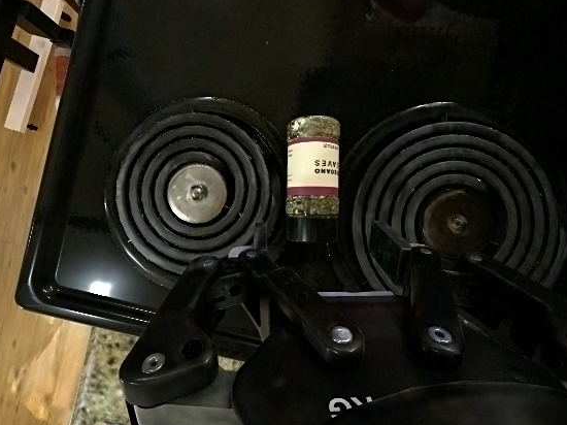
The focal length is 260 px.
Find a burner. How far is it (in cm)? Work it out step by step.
Pixel: (201, 185)
Edge pixels: (120, 219), (267, 157)
Apparent size = sqrt((267 - 120)^2 + (219 - 157)^2) = 160 px
Physical size ≈ 14.4 cm
Depth = focal length * physical size / apparent size = 260 * 14.4 / 160 = 23.4 cm
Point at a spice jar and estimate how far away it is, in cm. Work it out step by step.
Pixel: (322, 171)
Edge pixels: (312, 218), (313, 115)
Apparent size = sqrt((313 - 312)^2 + (218 - 115)^2) = 103 px
Physical size ≈ 8.1 cm
Depth = focal length * physical size / apparent size = 260 * 8.1 / 103 = 20.4 cm
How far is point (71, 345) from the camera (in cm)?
118.7
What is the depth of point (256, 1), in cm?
25.2
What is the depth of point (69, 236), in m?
0.253
